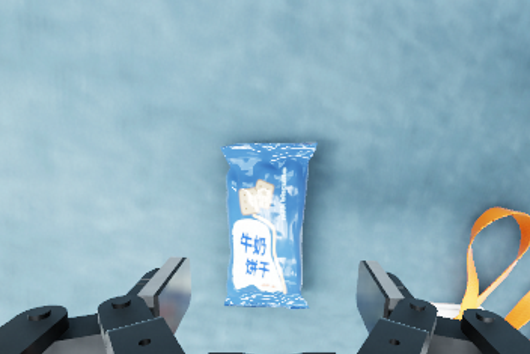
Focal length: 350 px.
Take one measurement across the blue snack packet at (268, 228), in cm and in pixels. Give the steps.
True size ~ 11.2 cm
Opposite edges: (268, 143), (268, 306)
Size in pixels = 306 - 143 = 163 px
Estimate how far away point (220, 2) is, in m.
0.21
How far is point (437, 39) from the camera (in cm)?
22.5
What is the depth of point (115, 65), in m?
0.21
